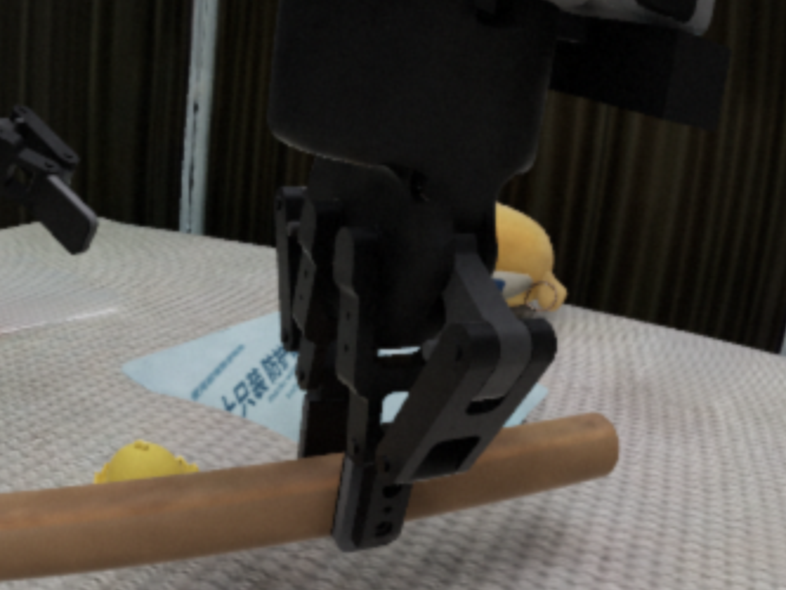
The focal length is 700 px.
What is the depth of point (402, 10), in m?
0.140
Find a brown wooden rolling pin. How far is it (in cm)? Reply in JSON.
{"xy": [57, 534], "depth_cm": 19.0}
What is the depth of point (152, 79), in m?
0.960
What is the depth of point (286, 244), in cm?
24.3
